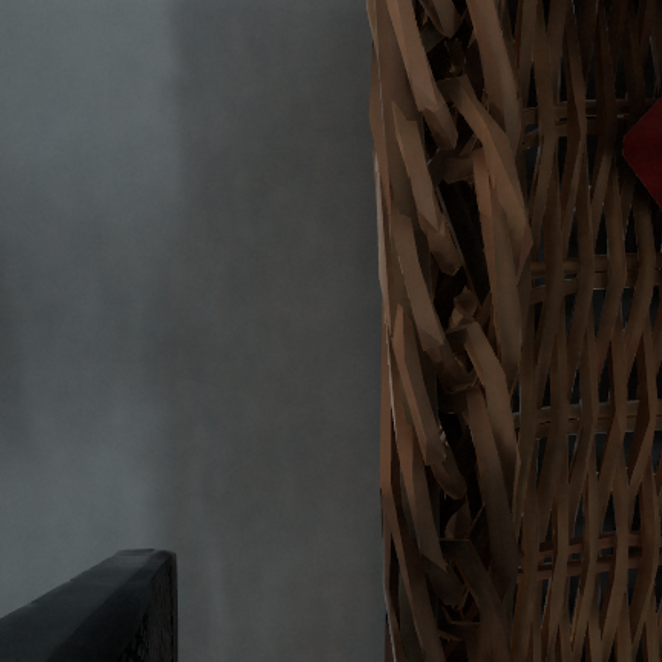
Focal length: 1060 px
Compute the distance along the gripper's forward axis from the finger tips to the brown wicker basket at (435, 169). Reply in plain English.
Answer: The fingertips would come level with the brown wicker basket after a forward move of 13 mm.
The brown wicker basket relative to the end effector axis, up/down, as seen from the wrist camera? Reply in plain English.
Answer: In the tool frame, the up-or-down offset from the tool line to the brown wicker basket is 47 mm up.
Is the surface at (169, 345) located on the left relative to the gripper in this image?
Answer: Yes
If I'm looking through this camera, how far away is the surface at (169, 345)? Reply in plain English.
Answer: The depth of the surface at (169, 345) is 165 mm.
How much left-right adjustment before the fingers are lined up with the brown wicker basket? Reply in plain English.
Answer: The left-right offset of the brown wicker basket with respect to the end effector is 1 mm to the left.
